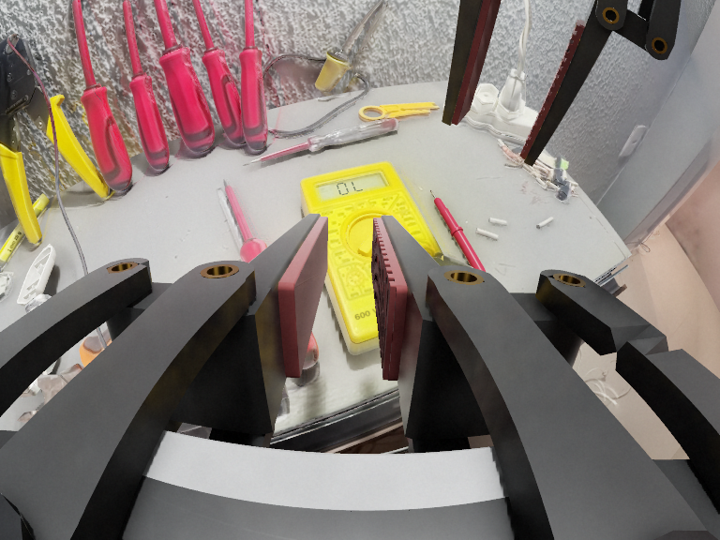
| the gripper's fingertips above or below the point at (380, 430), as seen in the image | above |
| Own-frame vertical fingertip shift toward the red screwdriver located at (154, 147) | up |
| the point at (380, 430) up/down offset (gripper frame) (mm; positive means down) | 124 |
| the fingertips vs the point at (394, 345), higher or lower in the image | higher |
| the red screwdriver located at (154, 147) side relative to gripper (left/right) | left |
